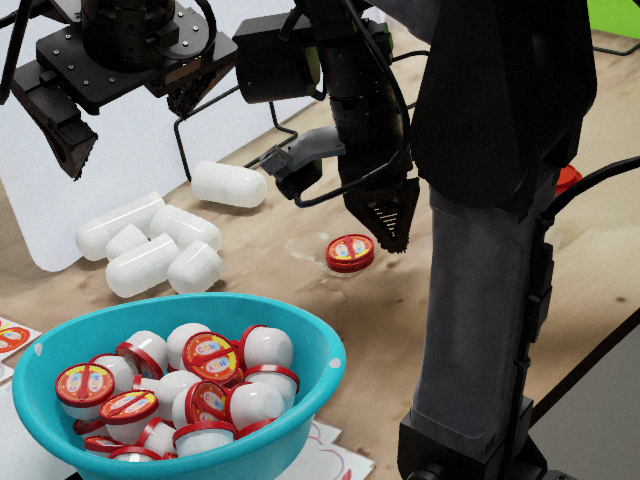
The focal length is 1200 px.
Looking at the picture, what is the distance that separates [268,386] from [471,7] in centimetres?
50.0

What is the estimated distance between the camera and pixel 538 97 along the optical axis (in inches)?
23.33

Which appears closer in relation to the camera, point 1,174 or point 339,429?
point 339,429

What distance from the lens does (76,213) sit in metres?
1.310

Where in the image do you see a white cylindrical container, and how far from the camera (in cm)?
(249, 191), 132.8 cm

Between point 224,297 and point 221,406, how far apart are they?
0.436 feet

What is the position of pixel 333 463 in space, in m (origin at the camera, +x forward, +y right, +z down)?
(0.972, 0.011, 0.182)

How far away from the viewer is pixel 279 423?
2.916 ft

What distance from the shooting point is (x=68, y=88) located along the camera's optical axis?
0.760 m

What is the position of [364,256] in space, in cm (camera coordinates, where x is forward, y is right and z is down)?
(120.6, 4.5, 1.7)

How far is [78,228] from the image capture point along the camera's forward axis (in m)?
1.301

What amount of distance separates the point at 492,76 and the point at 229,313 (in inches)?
22.24

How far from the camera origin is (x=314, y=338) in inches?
39.73

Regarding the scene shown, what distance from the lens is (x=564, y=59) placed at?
1.990 ft

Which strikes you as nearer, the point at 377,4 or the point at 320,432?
the point at 377,4

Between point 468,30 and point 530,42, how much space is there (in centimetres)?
3.6

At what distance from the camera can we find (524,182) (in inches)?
23.55

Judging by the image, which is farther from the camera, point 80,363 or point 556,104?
point 80,363
